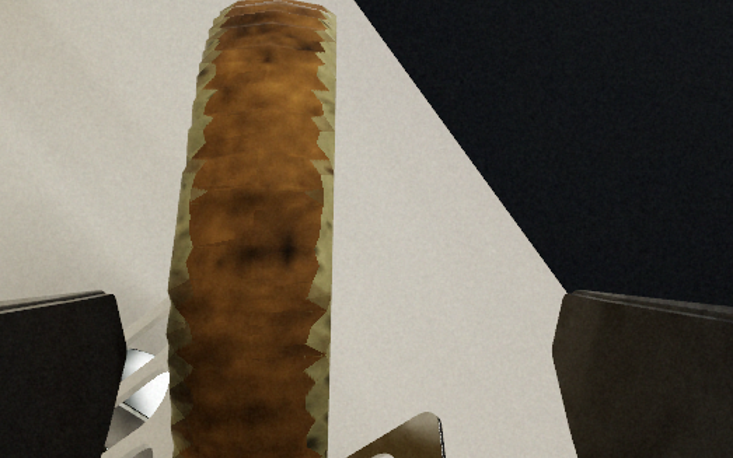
Query: Which has the larger depth value, point (x=16, y=401) or the bread slice near (x=248, y=205)?
Result: The bread slice near (x=248, y=205)
Query: depth from camera for point (x=473, y=207)
I need it in cm.
Result: 52.3 cm
Query: More than 6 cm between the camera and point (x=599, y=362)? Return a boolean.
Result: True
Query: Checking: how far is point (x=24, y=432) from my camera right now? I need it in cm.
Result: 8.7 cm
Query: Between point (x=30, y=402) and point (x=84, y=37), which is further from where the shot was taken?
Result: Point (x=84, y=37)
Query: Find the distance between point (x=342, y=287) and the camera. I need it in cm.
Result: 34.4 cm
Query: Measure how far the bread slice near (x=248, y=205) and point (x=16, y=401) are from each other. I need it in cm.
Result: 4.0 cm
